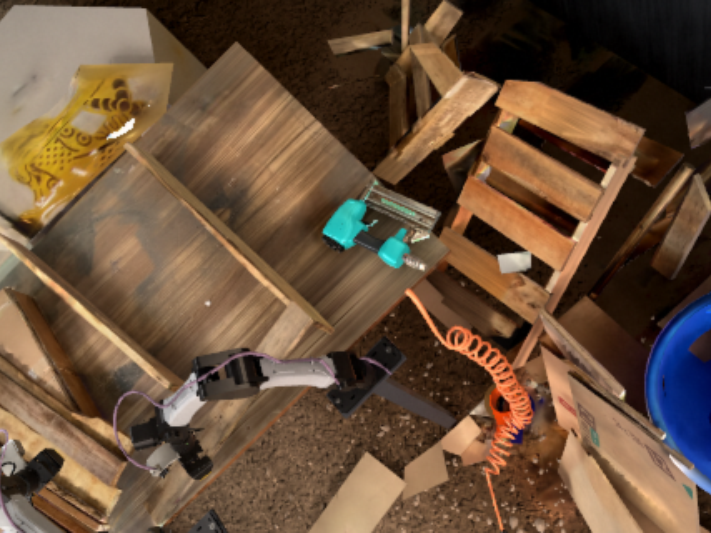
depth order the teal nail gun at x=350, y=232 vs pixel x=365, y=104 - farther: pixel x=365, y=104
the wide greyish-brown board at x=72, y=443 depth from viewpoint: 1.95 m
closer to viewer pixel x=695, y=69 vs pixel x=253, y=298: pixel x=253, y=298
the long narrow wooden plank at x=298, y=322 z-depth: 1.84 m
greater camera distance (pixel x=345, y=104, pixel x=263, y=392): pixel x=345, y=104
